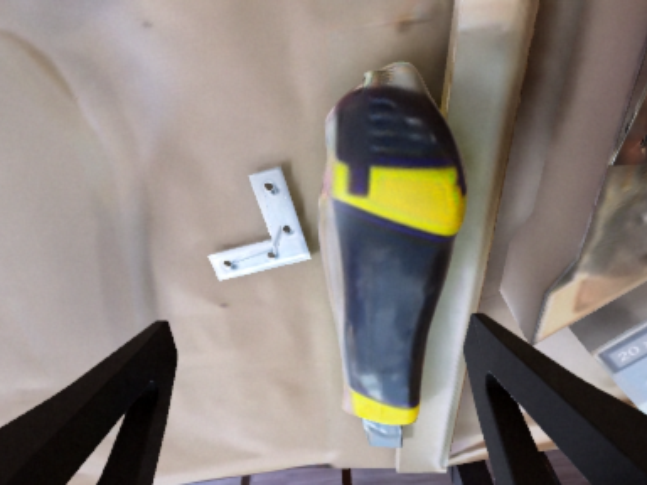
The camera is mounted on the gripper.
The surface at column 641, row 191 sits 118 millimeters from the camera.
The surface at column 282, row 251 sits 166 millimeters from the camera.
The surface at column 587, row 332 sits 162 millimeters from the camera.
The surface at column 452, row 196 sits 128 millimeters from the camera.
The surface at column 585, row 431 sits 65 millimeters from the camera.
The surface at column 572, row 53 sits 136 millimeters from the camera.
